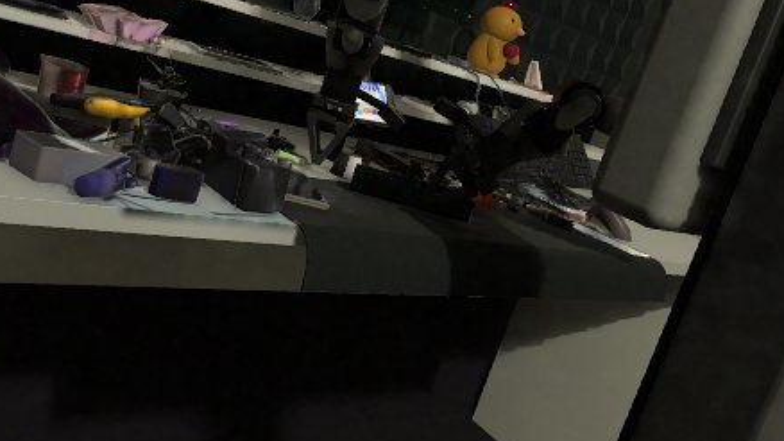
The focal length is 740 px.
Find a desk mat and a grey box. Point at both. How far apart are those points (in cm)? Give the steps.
Desk mat: at (521, 262), depth ≈ 106.3 cm
Grey box: at (40, 149), depth ≈ 70.8 cm
Offset across the image ≈ 58.1 cm
Depth offset = 106.3 − 70.8 = 35.5 cm
Distance = √(offset across the image² + depth offset²) = √(58.1² + 35.5²) = 68.1 cm
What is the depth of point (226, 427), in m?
1.668
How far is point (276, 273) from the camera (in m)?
1.507
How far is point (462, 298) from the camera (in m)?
2.001
